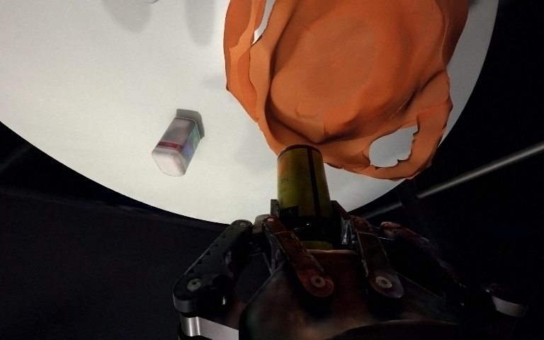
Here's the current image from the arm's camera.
**Tell me the sideways offset of the white container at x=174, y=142 relative to the end effector. (Unit: mm)**
Left by 185 millimetres.

**Quick check: fingertips to the white container, along the approach axis, how far? (Unit: mm)**
About 126 millimetres.

**Please tell me how far I should go up or down in the gripper's frame to center on the white container. (Unit: mm)**
Up by 56 millimetres.

